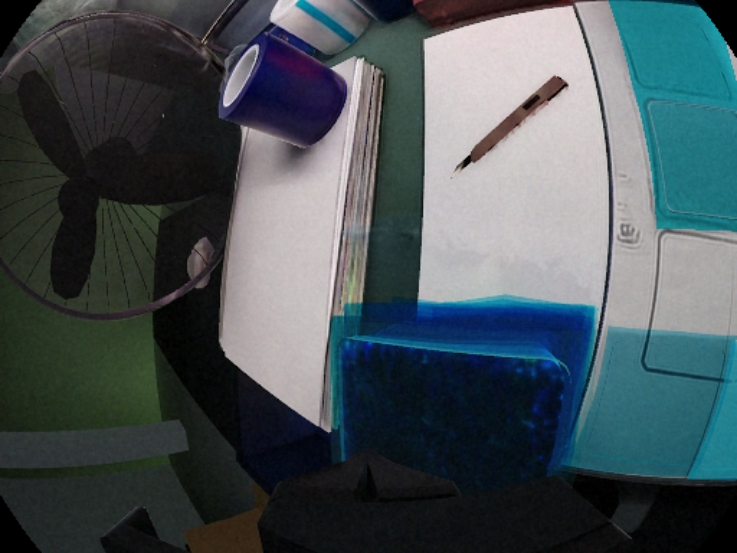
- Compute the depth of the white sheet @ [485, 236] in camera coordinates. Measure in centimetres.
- The camera is 26.2 cm from the white sheet @ [485, 236].
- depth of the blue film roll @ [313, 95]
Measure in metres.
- Estimated at 0.302 m.
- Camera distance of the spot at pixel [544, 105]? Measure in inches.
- The camera is 8.6 in from the spot at pixel [544, 105].
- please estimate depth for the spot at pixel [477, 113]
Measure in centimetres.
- The depth is 26.6 cm.
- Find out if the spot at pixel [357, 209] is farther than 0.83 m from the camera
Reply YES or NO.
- NO
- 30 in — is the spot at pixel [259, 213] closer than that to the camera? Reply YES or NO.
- YES
